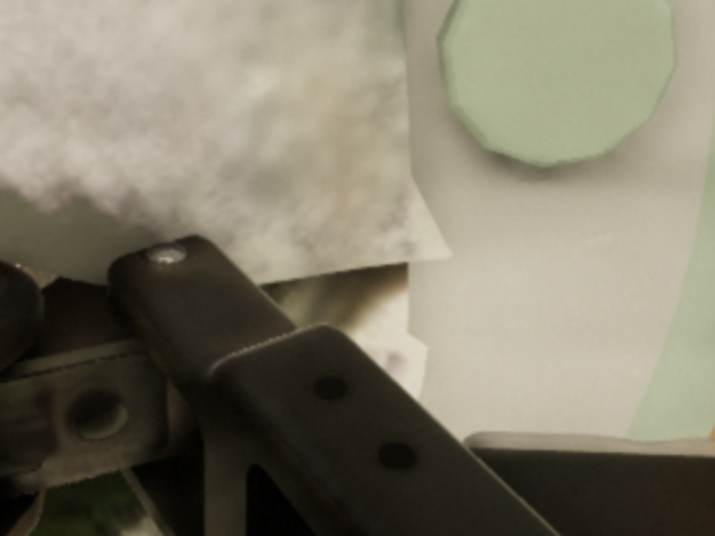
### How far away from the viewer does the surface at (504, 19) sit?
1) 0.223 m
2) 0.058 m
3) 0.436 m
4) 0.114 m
4

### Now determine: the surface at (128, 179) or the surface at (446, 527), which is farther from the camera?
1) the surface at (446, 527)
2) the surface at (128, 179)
2

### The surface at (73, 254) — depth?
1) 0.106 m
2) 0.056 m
1

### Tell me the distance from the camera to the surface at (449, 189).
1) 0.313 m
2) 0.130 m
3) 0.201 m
2

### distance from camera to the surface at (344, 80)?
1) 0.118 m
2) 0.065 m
1

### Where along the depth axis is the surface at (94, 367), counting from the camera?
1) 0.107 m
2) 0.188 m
1

